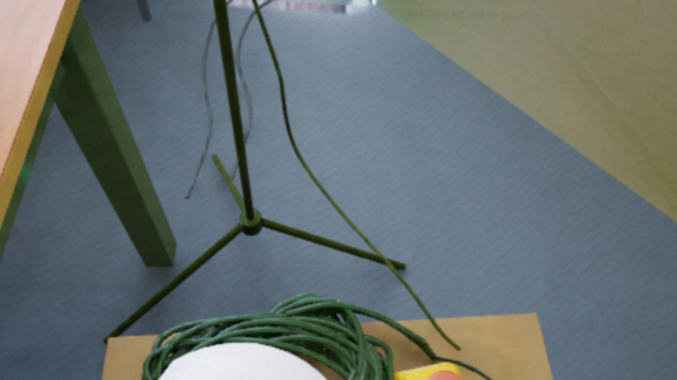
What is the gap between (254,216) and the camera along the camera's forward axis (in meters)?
1.077

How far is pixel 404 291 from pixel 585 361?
1.394 ft

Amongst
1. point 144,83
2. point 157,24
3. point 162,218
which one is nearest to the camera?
point 162,218

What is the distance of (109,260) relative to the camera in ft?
4.278

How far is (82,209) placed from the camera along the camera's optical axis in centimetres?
136.3

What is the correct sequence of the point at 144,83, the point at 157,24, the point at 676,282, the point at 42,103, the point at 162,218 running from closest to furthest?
the point at 42,103, the point at 162,218, the point at 676,282, the point at 144,83, the point at 157,24

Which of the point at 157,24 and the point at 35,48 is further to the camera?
the point at 157,24

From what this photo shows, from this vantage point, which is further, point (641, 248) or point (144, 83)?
point (144, 83)

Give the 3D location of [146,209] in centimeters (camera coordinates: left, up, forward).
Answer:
(34.8, -3.6, 107.7)

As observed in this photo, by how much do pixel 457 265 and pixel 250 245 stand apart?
0.484 m

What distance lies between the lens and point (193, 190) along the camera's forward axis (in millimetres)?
1406

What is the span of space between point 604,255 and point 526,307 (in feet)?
0.861

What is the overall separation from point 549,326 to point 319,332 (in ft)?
2.820

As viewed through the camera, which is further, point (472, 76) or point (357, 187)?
point (472, 76)

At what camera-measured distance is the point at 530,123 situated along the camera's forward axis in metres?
1.581

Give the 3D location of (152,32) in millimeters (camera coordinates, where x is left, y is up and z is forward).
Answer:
(526, 448, 1660)

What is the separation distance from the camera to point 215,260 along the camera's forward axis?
51.88 inches

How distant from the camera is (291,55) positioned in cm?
165.0

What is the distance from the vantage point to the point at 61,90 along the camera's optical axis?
0.789 m

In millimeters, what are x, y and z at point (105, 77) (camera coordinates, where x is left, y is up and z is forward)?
(328, 159, 834)

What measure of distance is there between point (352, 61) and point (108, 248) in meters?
0.817

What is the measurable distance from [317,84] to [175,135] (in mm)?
403

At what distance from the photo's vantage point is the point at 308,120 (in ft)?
5.038
